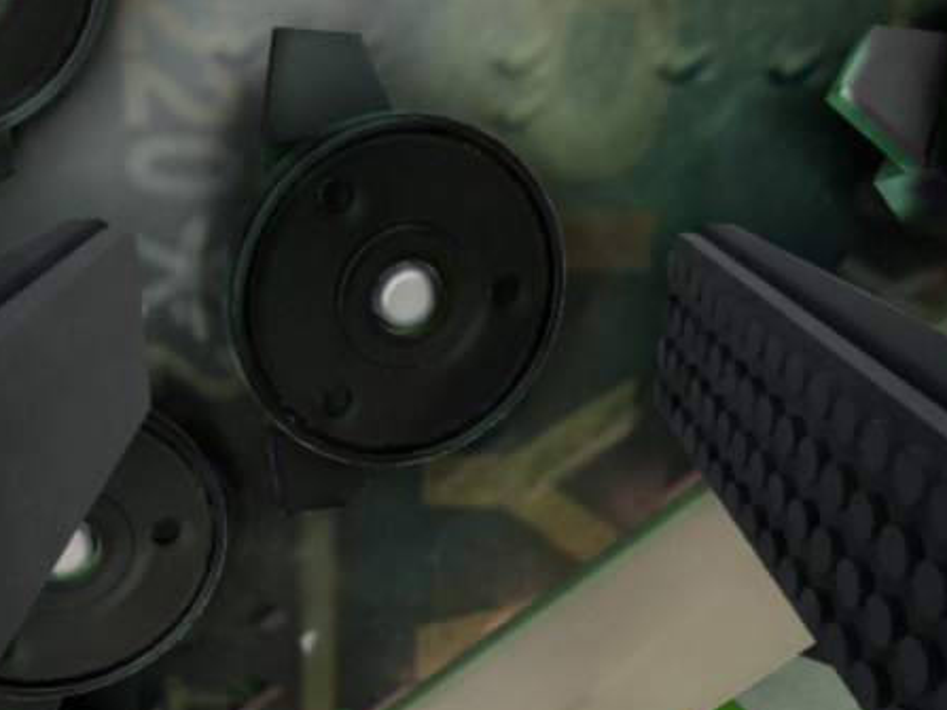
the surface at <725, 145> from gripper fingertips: 5.3 cm
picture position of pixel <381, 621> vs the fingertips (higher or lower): lower
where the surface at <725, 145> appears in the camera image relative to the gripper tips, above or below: above
